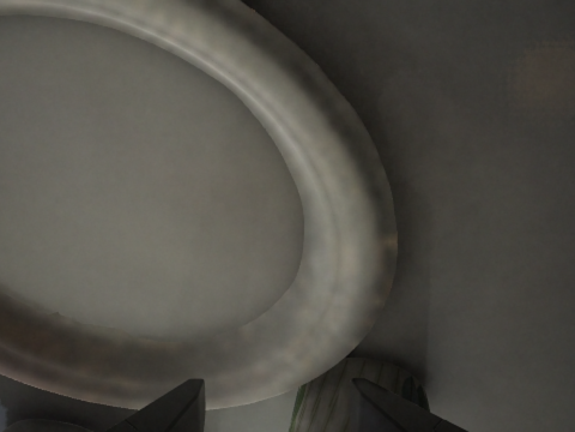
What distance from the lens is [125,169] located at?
0.201 meters

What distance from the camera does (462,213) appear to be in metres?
0.199

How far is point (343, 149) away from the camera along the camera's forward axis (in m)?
0.165

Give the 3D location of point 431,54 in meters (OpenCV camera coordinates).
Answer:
(0.041, -0.045, 0.163)

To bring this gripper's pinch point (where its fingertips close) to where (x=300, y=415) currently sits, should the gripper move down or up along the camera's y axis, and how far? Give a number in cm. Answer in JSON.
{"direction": "down", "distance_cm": 4.0}

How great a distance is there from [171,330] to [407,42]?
168mm

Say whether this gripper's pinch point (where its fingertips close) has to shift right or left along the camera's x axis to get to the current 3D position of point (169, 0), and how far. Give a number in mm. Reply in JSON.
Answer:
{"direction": "left", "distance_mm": 27}

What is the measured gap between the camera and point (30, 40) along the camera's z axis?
171 millimetres

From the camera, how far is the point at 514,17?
0.505ft

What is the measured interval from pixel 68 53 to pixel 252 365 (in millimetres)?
150

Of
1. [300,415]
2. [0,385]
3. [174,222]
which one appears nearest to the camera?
[174,222]

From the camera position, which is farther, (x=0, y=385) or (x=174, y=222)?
(x=0, y=385)

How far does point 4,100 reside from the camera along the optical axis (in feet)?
0.612

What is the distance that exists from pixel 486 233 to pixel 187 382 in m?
0.119

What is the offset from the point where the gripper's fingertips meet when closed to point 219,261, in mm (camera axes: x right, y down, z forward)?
(-24, -28, 78)

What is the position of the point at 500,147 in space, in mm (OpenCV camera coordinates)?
(66, -21, 180)

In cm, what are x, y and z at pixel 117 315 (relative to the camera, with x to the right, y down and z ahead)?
(-7.8, 4.6, 25.9)

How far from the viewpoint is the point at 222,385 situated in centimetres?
26.0

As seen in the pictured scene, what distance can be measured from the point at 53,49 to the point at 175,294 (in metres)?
0.114

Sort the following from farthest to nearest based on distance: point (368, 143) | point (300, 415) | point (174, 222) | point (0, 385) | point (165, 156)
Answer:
1. point (0, 385)
2. point (300, 415)
3. point (174, 222)
4. point (165, 156)
5. point (368, 143)

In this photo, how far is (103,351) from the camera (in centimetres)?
27.2

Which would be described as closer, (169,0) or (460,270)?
(169,0)

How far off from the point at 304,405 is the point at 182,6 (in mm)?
175

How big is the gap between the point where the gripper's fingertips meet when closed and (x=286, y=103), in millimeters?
77

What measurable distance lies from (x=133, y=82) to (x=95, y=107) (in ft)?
0.059

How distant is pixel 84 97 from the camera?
183mm

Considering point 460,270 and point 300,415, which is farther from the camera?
point 300,415
